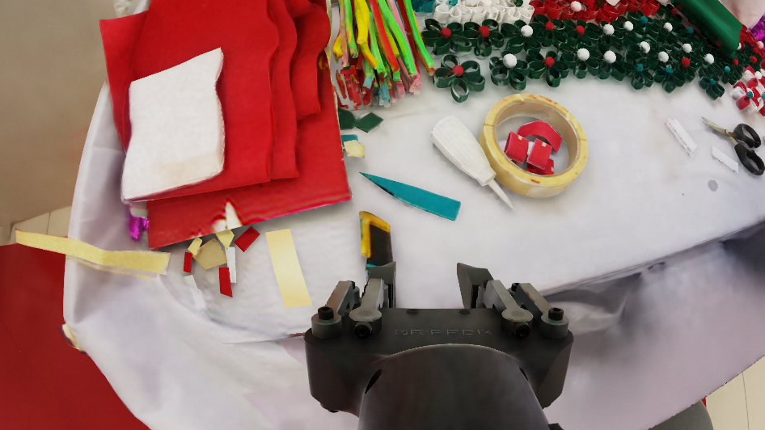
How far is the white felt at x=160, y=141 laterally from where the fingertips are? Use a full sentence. The horizontal offset in the image from the tool tip to the white felt at x=160, y=141 is 22 cm to the left.
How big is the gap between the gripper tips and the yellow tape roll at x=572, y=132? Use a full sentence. The distance separating the yellow tape roll at x=572, y=132 from the fingertips is 18 cm.
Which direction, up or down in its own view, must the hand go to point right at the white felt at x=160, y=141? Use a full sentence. For the fingers to point right at the white felt at x=160, y=141, the wrist-cam view says move up.
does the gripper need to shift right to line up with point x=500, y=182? Yes
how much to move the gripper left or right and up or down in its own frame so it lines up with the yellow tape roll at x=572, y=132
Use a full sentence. In the end effector's frame, pointing the fingers straight at the yellow tape roll at x=572, y=132 calls for a shift of 13 cm to the right and 9 cm up.
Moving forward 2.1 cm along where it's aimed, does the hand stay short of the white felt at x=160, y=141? Yes
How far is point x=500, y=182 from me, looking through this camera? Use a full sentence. Point x=500, y=182 appears at a camera distance of 29 cm.
